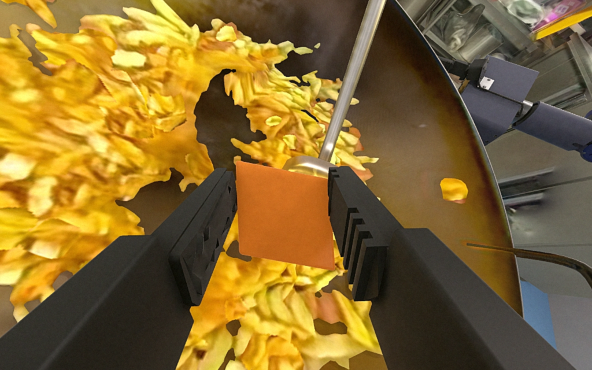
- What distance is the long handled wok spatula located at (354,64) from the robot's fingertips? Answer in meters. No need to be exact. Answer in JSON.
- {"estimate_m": 0.25}
